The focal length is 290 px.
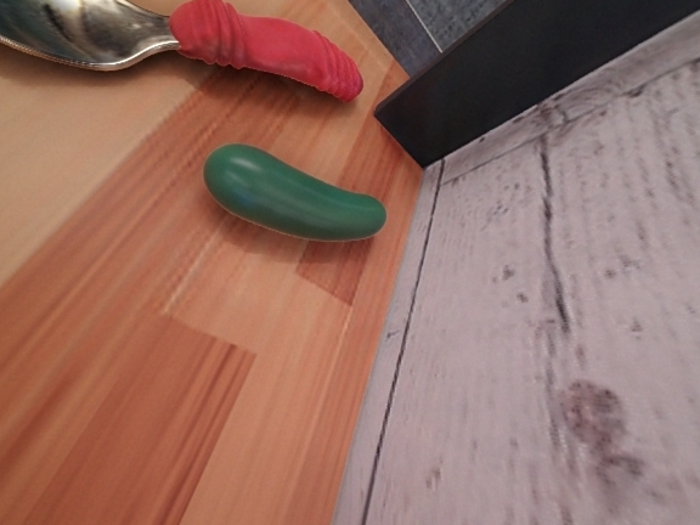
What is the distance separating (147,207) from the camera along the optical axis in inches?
3.28

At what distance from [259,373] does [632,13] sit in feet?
0.568

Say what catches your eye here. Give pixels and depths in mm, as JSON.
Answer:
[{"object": "spoon", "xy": [57, 4], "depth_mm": 80}, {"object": "green cucumber", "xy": [326, 215], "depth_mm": 96}]

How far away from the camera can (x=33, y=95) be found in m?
0.074

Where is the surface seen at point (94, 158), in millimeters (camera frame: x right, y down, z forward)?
(-69, -28, 79)

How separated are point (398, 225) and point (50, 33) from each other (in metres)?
0.133

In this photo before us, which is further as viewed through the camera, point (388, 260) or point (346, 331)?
point (388, 260)

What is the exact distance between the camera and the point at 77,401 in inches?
2.60

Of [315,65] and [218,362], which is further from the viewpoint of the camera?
[315,65]

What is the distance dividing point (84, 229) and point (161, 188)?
0.071 feet

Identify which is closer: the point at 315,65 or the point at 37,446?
the point at 37,446

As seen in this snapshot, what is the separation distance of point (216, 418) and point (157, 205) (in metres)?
0.064

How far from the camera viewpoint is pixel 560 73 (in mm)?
116

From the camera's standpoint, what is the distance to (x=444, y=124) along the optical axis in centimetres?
14.9

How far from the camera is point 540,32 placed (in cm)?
10.9

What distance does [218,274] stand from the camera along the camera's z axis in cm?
9.1

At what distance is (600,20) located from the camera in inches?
3.96

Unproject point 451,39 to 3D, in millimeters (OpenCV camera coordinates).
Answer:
(69, -152, 198)
